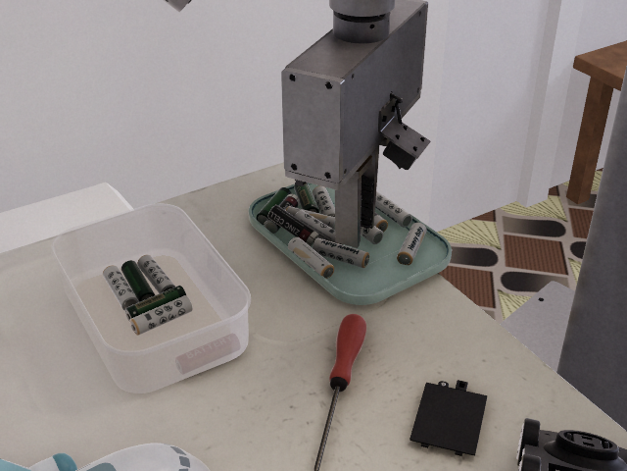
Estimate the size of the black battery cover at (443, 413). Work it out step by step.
True size ≈ 4.4 cm
Edge pixels: (418, 407), (481, 423)
Size in the image = √((481 − 418)² + (423 − 407)²) = 65 px
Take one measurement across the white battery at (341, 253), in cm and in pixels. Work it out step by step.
True size ≈ 5.1 cm
Edge pixels: (313, 245), (369, 261)
Size in the image = √((369 − 313)² + (261 − 245)²) = 58 px
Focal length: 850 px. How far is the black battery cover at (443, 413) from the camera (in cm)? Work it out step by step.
Depth = focal length × true size ÷ size in the image = 850 × 4.4 ÷ 65 = 57.5 cm
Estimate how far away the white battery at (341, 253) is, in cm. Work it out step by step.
Depth = focal length × true size ÷ size in the image = 850 × 5.1 ÷ 58 = 74.7 cm
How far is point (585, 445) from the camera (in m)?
0.503
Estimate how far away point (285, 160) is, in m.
0.600
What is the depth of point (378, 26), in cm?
59.2
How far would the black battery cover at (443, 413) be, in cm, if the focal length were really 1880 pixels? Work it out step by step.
Depth = focal length × true size ÷ size in the image = 1880 × 4.4 ÷ 65 = 127.3 cm
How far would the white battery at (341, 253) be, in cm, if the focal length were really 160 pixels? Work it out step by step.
Depth = focal length × true size ÷ size in the image = 160 × 5.1 ÷ 58 = 14.1 cm
